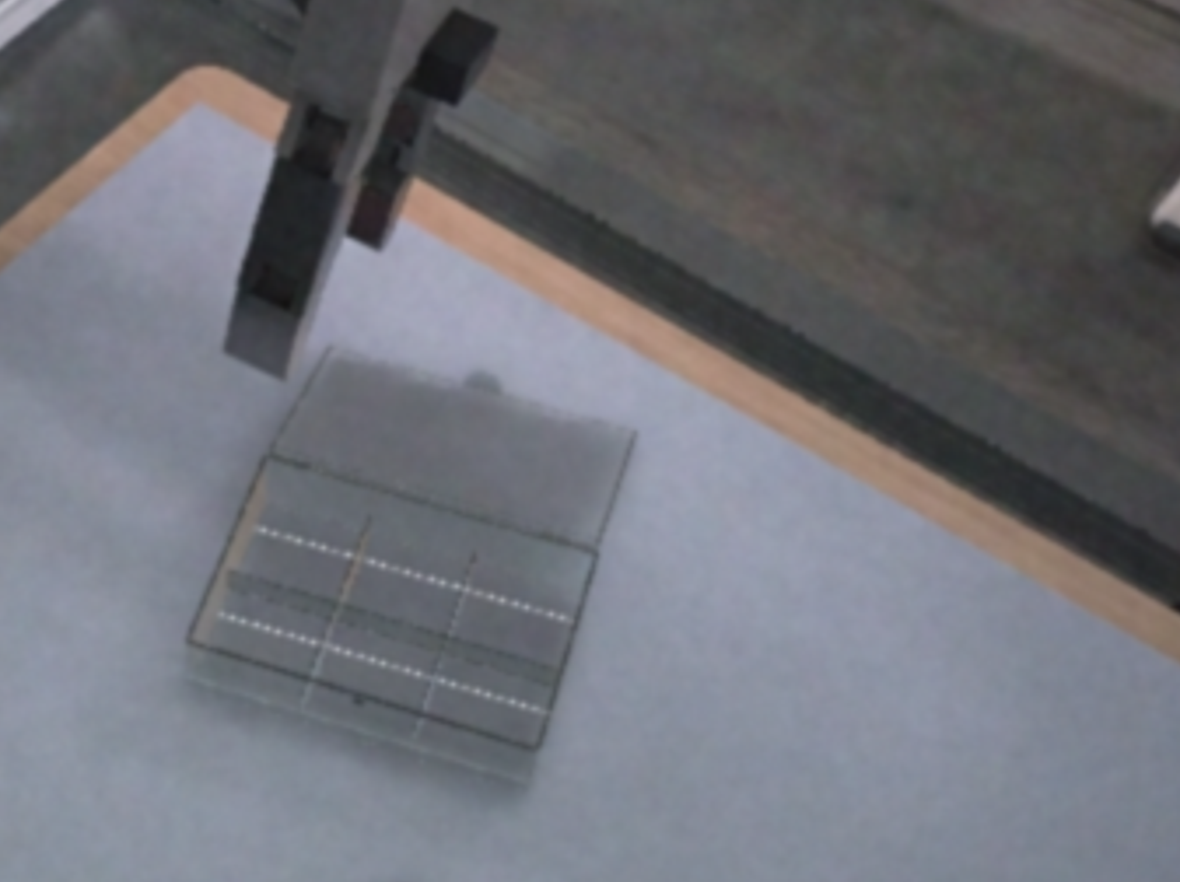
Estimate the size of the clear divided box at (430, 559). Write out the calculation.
Real span: about 18.3 cm
Opposite edges: (245, 502), (584, 608)
Span in the image = sqrt((584 - 245)^2 + (608 - 502)^2) = 355 px
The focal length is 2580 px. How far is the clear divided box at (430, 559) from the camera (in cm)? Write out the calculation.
Depth = focal length * real span / span in the image = 2580 * 18.3 / 355 = 133.0 cm
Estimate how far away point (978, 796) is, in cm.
126.3
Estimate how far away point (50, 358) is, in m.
1.435
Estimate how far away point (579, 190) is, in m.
2.314
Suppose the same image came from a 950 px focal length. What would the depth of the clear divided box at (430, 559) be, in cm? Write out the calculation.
Depth = focal length * real span / span in the image = 950 * 18.3 / 355 = 49.0 cm
